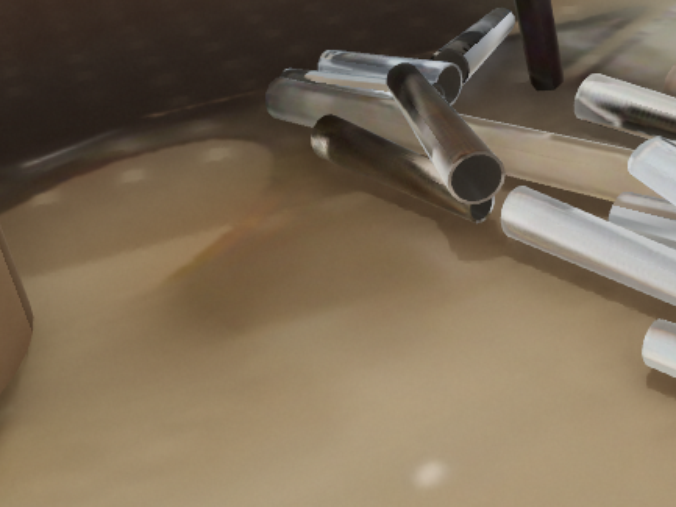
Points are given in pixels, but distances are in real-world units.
- Based on this photo, what's the distance between the point at [619, 230] and the point at [464, 173]?
- My estimate is 26 mm.
- Based on this photo, what's the distance between the point at [611, 177] and the point at [472, 216]?
- My estimate is 20 mm.
- Based on this photo, what's the distance between the point at [436, 94] and the point at [387, 178]?
- My estimate is 15 mm.
- Distance from camera to the point at [619, 230]: does it exceed 50 mm?
- yes
- Give me the depth of the point at [387, 178].
- The point at [387, 178] sits about 135 mm away.
